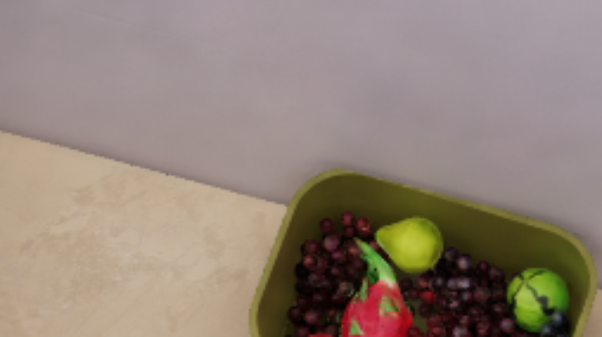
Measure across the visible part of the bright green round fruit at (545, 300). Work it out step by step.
Real size ≈ 7.3 cm
Edges: (507, 300), (568, 300)
Apparent size = 568 - 507 = 61 px
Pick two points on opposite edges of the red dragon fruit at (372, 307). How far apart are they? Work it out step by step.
Real size ≈ 7.4 cm
Edges: (348, 306), (409, 310)
Apparent size = √((409 - 348)² + (310 - 306)²) = 61 px
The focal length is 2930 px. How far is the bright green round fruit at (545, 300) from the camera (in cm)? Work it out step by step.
Distance from the camera = focal length · real size / apparent size = 2930 · 7.3 / 61 = 350.6 cm
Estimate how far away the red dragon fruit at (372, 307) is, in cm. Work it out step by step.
Distance from the camera = focal length · real size / apparent size = 2930 · 7.4 / 61 = 355.4 cm
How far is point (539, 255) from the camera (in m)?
3.558
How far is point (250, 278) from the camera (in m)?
3.683
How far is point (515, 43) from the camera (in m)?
3.101
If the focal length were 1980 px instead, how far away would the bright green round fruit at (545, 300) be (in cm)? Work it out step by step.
Distance from the camera = focal length · real size / apparent size = 1980 · 7.3 / 61 = 237.0 cm
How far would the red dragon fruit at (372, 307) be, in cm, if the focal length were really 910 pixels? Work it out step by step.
Distance from the camera = focal length · real size / apparent size = 910 · 7.4 / 61 = 110.4 cm
